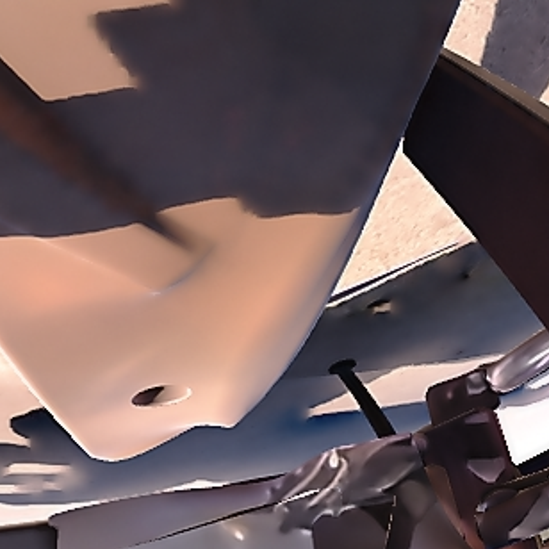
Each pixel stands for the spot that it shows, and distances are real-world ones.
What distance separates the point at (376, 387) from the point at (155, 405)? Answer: About 711 millimeters, straight-line.
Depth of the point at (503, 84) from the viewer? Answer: Roughly 74 millimeters.
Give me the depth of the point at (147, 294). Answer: It's about 94 millimeters away.
